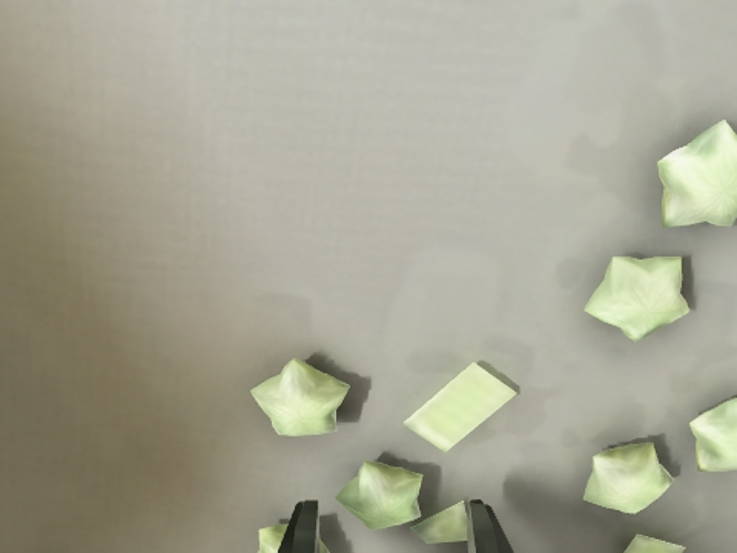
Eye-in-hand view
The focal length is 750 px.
Operator: Tell me which of the paper offcut at <436, 530> and pixel <76, 31> is more distant from the lens.
Robot: The paper offcut at <436, 530>
Operator: Length of the straight line joining the paper star at <376, 487> and pixel <447, 157>?
Robot: 5.9 centimeters
Operator: For the log: distance between the green paper scrap at <456, 409> and the paper offcut at <436, 530>?
Robot: 2.9 centimeters
Operator: Depth estimate for the paper star at <376, 487>, please.
Robot: 13.0 centimeters
Operator: Which is nearer in depth, pixel <137, 501> or pixel <126, 29>?
Robot: Pixel <126, 29>
